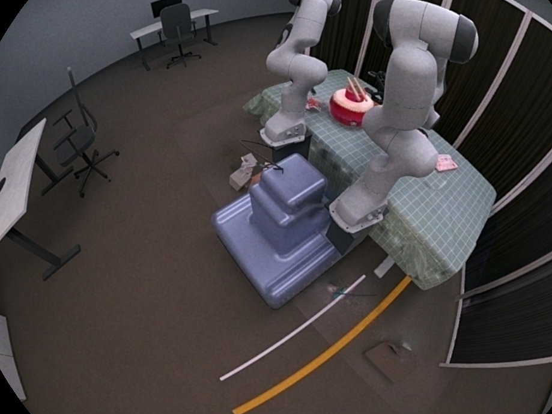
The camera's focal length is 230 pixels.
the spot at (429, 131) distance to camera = 110.9 cm
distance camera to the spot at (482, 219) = 79.2 cm
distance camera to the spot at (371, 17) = 119.3 cm
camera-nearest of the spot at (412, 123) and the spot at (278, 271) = the spot at (412, 123)
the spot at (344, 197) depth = 76.6 cm
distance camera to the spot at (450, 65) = 102.2 cm
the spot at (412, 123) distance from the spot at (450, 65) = 134.4 cm
